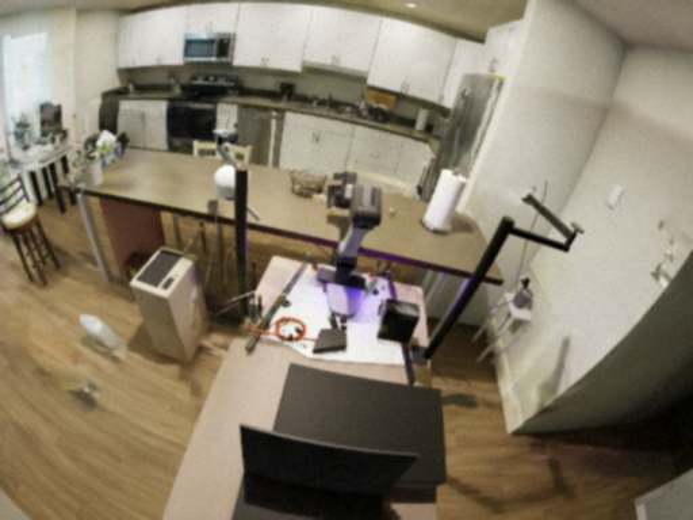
- How far is the dehumidifier at (x=179, y=336) from where the picture was taken in m?
= 1.39
- Would you say the white paper towel roll at (x=454, y=187) or the surface at (x=131, y=234) is farther from the camera?
= surface at (x=131, y=234)
- how far between the white paper towel roll at (x=454, y=187) and the dehumidifier at (x=179, y=336)
Use m.
= 1.61
- Of the surface at (x=241, y=375) and the surface at (x=506, y=260), which one is farther from the camera?
= surface at (x=506, y=260)
- I need to know: is the surface at (x=202, y=348) nearer the camera than the surface at (x=340, y=267) is? True or false?
= False
- How far does the surface at (x=270, y=270) sit from the surface at (x=131, y=234) in m?
= 1.24
- Please identify which of the surface at (x=351, y=369) and the surface at (x=270, y=270) is nearest the camera.
= surface at (x=351, y=369)
